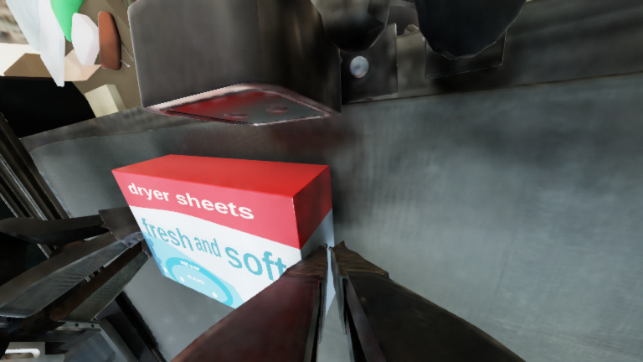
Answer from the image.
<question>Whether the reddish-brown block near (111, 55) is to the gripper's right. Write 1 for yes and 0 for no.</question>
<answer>0</answer>
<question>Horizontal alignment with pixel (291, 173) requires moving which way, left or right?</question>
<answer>Left, that's it.</answer>
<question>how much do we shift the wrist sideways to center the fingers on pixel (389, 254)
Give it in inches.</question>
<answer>Best guess: 1.3 inches right.</answer>
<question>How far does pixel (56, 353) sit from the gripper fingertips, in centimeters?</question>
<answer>The fingertips are 22.4 centimeters from pixel (56, 353).</answer>
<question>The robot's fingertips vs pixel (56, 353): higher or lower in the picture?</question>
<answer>The robot's fingertips are higher in the picture.</answer>
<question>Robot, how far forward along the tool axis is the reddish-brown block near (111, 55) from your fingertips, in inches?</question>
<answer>Around 9.5 inches forward.</answer>
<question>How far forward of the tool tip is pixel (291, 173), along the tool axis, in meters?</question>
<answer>Roughly 0.006 meters.</answer>
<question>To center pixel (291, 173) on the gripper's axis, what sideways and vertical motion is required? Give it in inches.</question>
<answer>The gripper should go 0.6 inches left and 1.5 inches up.</answer>
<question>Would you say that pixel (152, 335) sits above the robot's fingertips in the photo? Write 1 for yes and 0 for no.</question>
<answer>0.</answer>
